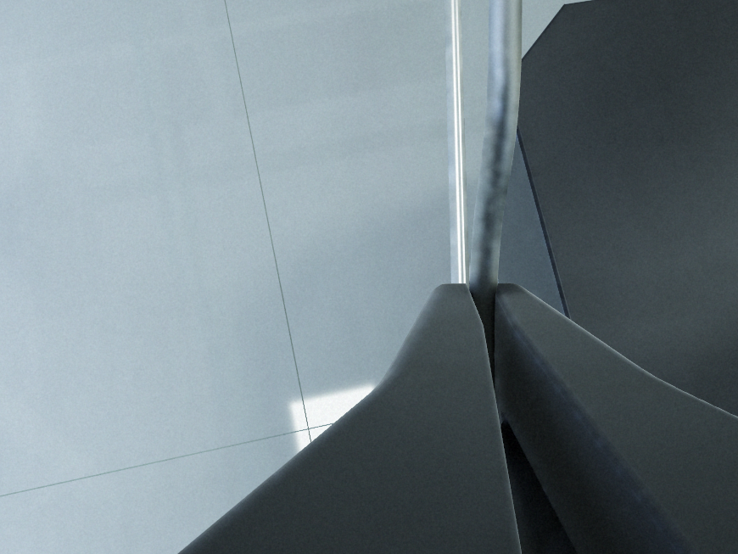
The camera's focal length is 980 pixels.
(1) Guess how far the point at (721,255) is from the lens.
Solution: Approximately 66.6 cm
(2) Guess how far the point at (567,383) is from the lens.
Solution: Approximately 6.5 cm
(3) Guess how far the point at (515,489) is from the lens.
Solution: Approximately 8.8 cm
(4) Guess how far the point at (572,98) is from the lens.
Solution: Approximately 72.0 cm
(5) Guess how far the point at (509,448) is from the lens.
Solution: Approximately 9.0 cm
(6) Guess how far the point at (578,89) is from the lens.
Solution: Approximately 72.3 cm
